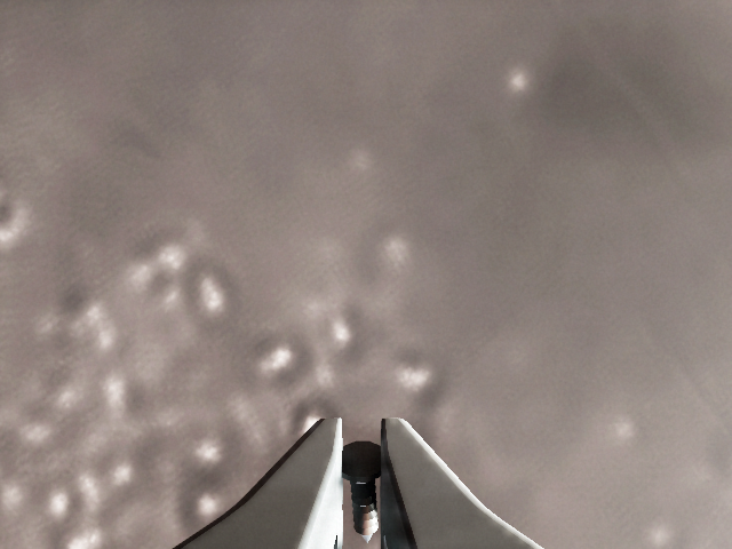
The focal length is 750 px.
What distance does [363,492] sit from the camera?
9.7 centimetres

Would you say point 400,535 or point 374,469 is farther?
point 374,469

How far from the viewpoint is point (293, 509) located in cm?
6.2

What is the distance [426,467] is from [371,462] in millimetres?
22

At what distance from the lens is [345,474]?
0.308 feet

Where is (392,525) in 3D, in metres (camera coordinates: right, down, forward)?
(0.002, 0.023, 0.070)

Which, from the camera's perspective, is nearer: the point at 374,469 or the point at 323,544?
the point at 323,544

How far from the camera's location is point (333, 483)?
76 mm

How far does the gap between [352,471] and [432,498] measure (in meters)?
0.030

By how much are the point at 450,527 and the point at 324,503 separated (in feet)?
0.045

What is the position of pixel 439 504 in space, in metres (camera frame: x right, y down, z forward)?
(0.006, 0.019, 0.063)

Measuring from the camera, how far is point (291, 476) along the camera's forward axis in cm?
7.1

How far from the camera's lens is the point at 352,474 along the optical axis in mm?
94

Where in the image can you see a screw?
[363, 471]

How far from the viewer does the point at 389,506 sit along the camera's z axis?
0.073 m

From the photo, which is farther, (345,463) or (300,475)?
(345,463)

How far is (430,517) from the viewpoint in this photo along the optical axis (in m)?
0.060
